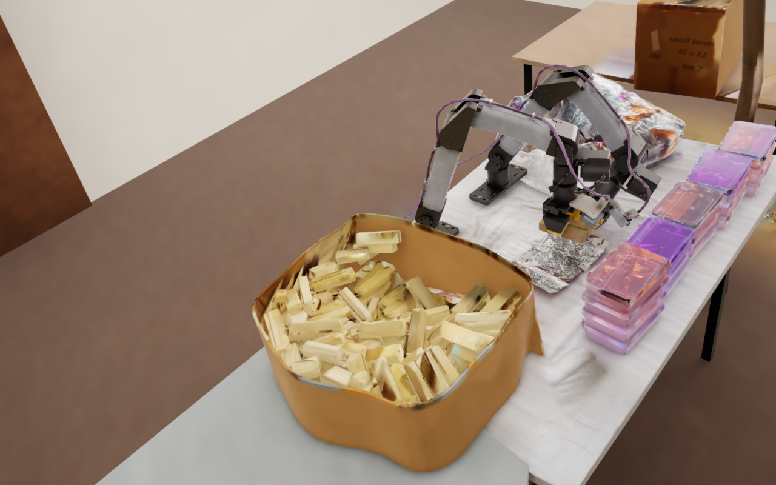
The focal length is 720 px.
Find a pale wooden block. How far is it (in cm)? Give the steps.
Position in the image: (318, 326)
Endpoints: (288, 331), (341, 326)
Apparent size = √((341 - 288)² + (331 - 326)²) = 53 px
Real size ≈ 11.1 cm
Distance = focal length · real size / apparent size = 720 · 11.1 / 53 = 150.8 cm
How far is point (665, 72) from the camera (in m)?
2.420
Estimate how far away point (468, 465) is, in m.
1.381
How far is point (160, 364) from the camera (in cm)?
273.7
